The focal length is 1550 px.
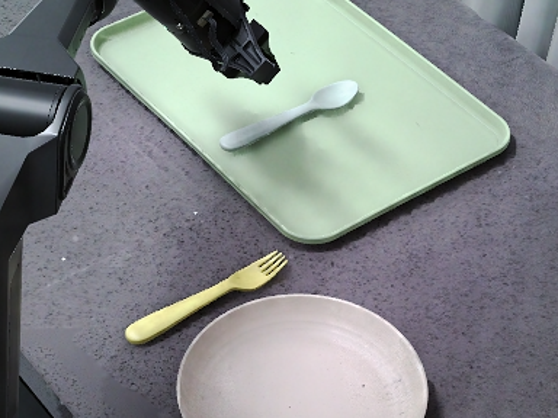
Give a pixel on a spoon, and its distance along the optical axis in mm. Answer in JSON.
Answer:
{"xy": [343, 89], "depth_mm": 1519}

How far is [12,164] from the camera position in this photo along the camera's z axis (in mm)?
1001

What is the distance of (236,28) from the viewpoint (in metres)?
1.335

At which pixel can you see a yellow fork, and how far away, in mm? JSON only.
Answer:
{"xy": [147, 327], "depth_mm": 1282}

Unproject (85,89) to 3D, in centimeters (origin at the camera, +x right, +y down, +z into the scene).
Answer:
(-13.3, -8.2, 106.5)

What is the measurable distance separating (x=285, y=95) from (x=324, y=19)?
13.2 centimetres

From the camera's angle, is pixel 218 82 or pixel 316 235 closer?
pixel 316 235

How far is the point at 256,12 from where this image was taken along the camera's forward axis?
1.620 metres

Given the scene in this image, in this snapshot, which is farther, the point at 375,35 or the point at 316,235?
the point at 375,35

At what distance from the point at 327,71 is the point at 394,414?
445 mm

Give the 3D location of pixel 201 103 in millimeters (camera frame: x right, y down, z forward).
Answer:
(-76, -102, 1508)

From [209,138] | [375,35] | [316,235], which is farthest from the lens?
[375,35]

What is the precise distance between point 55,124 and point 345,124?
1.730 feet

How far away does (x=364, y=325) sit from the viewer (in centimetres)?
127.5

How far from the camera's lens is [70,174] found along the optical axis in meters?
1.034

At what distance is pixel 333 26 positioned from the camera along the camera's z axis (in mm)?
1605

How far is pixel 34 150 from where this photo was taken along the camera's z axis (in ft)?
3.288

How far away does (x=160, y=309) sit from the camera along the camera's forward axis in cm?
129.9

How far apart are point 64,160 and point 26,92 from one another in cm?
5.3
